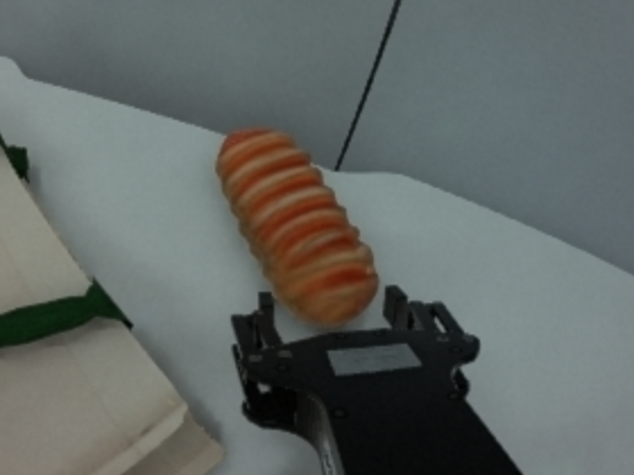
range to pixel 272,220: 9.1 inches
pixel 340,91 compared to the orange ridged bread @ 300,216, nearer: The orange ridged bread @ 300,216
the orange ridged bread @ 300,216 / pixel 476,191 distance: 7.1 inches
